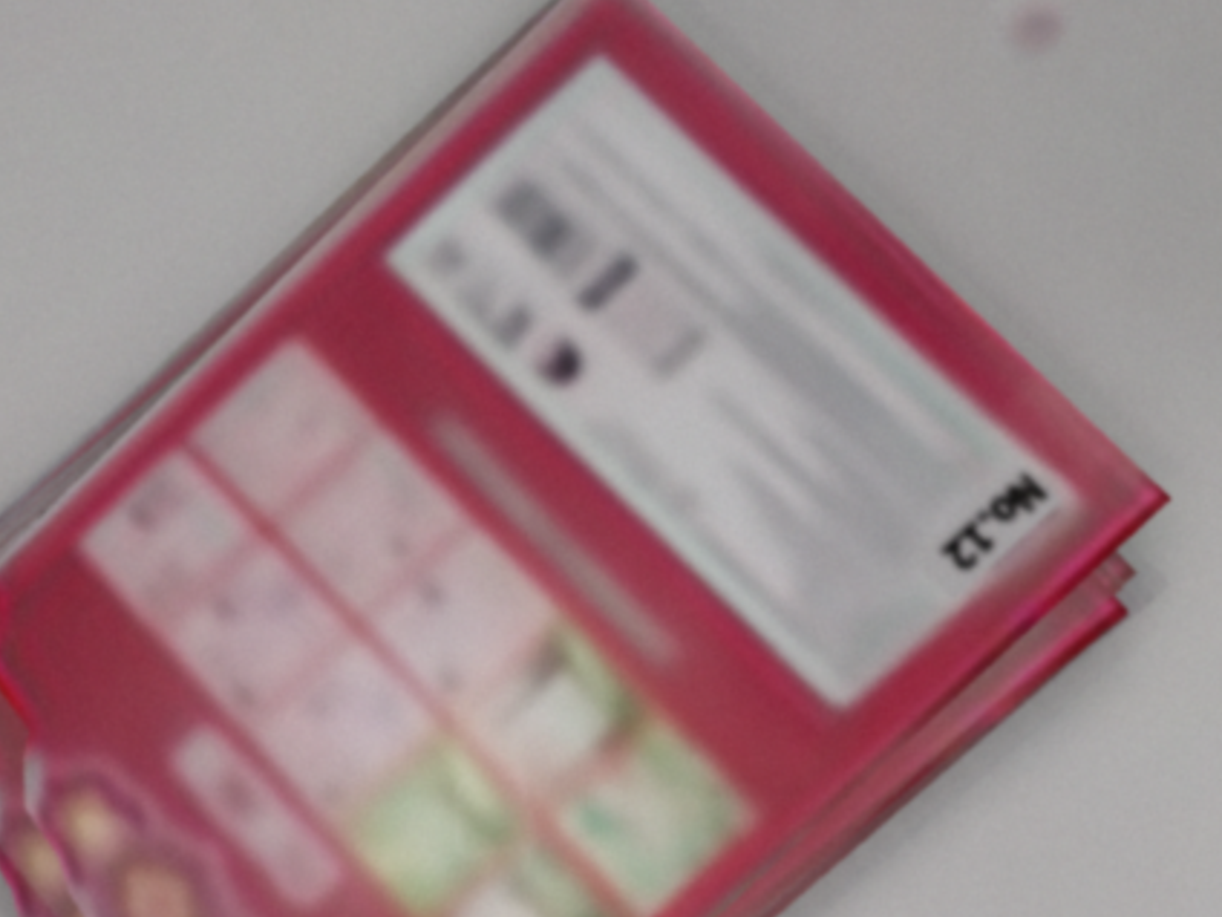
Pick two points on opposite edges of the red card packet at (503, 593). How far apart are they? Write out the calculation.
Real span ≈ 14.6 cm
Endpoints: (229, 294), (781, 897)
Apparent span = sqrt((781 - 229)^2 + (897 - 294)^2) = 818 px
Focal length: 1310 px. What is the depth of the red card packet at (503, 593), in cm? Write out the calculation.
Depth = focal length * real span / apparent span = 1310 * 14.6 / 818 = 23.4 cm
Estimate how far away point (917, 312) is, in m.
0.22
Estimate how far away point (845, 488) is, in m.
0.22
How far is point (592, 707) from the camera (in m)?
0.23
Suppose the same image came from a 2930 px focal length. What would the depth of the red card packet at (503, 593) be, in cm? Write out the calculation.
Depth = focal length * real span / apparent span = 2930 * 14.6 / 818 = 52.3 cm
